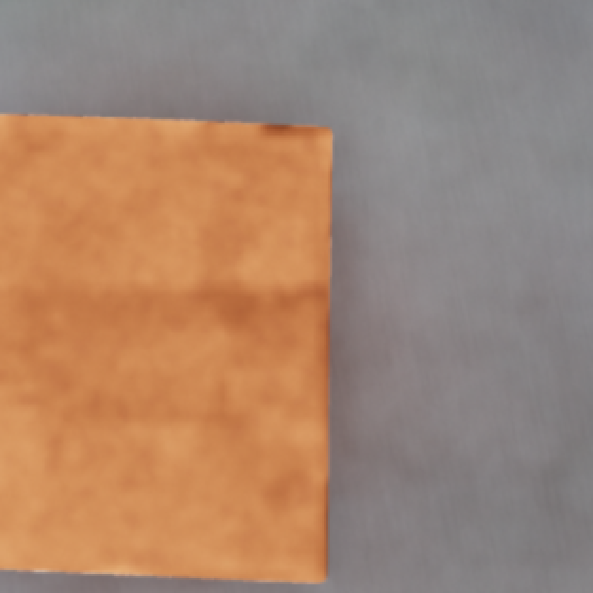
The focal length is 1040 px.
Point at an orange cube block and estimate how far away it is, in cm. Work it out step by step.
Position in the image: (158, 434)
Endpoints: (95, 573), (113, 117)
Apparent size = √((113 − 95)² + (573 − 117)²) = 456 px
Physical size ≈ 5.9 cm
Depth = focal length × physical size / apparent size = 1040 × 5.9 / 456 = 13.5 cm
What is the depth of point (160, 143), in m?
0.140
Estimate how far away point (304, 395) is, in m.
0.136
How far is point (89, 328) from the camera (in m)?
0.136
